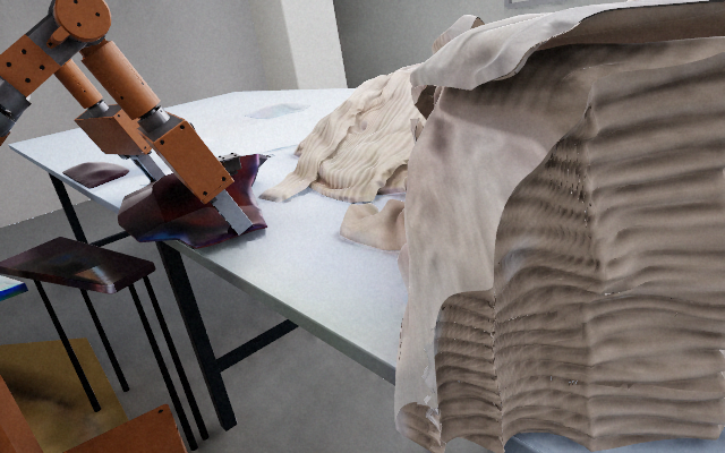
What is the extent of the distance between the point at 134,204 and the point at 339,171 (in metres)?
0.354

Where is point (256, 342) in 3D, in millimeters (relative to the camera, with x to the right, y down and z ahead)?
(-319, 349, 1461)

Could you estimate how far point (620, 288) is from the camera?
24.0 cm

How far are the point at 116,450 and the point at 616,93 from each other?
48.60 inches

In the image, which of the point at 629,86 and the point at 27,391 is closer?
the point at 629,86

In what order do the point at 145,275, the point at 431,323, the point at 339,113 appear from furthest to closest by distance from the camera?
1. the point at 145,275
2. the point at 339,113
3. the point at 431,323

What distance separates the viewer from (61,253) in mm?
1381

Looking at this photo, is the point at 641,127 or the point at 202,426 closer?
the point at 641,127

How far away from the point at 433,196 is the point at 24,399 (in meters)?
2.029

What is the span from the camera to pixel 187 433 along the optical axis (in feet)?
4.498

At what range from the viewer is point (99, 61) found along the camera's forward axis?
20.47 inches

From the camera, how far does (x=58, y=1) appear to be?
1.436 feet

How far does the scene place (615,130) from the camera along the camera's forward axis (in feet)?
0.731

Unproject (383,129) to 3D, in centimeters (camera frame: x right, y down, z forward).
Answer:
(3.7, -17.1, 85.8)

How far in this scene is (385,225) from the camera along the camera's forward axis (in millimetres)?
585

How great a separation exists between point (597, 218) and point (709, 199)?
1.99 inches

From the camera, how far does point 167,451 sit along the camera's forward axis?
41.77 inches

